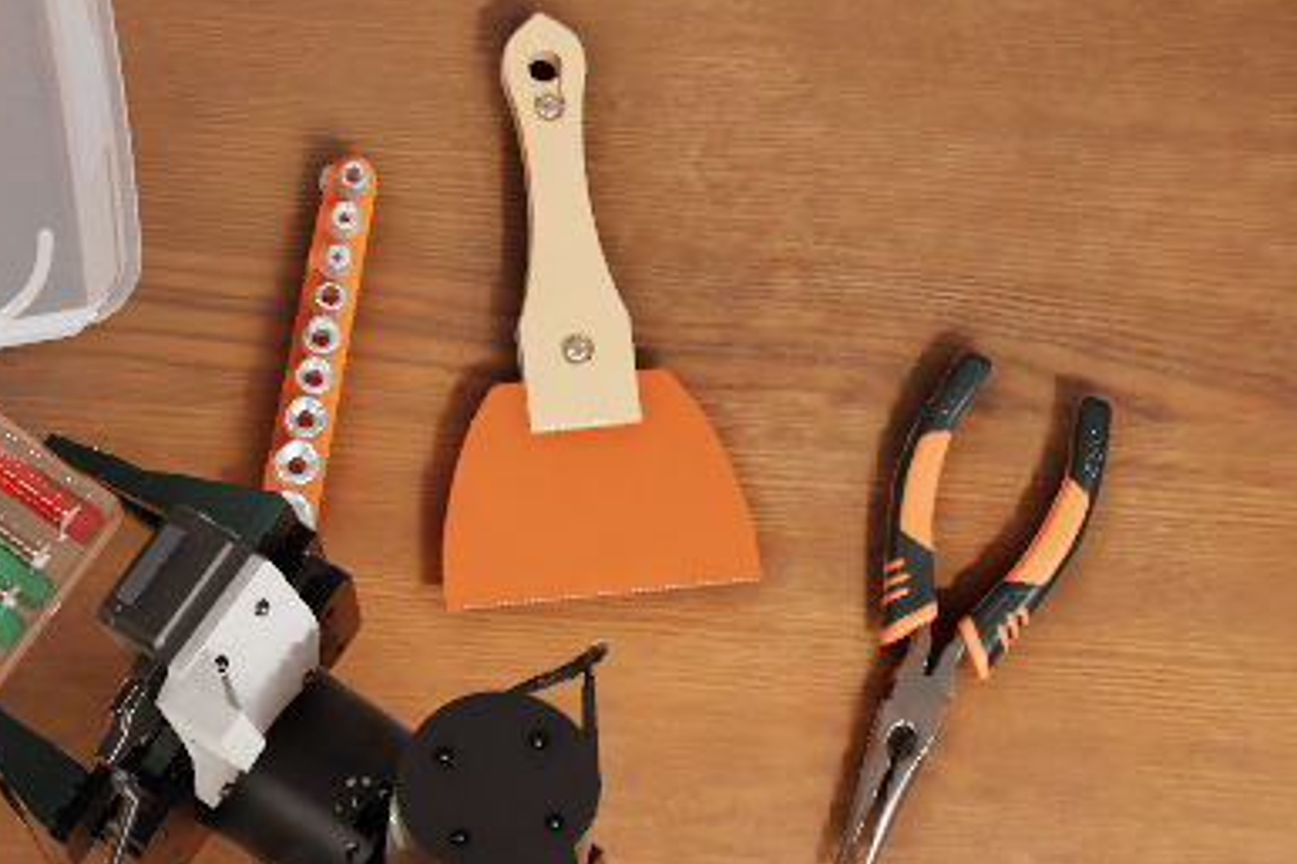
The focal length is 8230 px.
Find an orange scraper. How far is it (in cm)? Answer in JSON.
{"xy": [582, 512], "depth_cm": 251.4}
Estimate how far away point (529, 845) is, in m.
2.247
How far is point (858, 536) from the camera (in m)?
2.528
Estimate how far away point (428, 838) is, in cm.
224.9
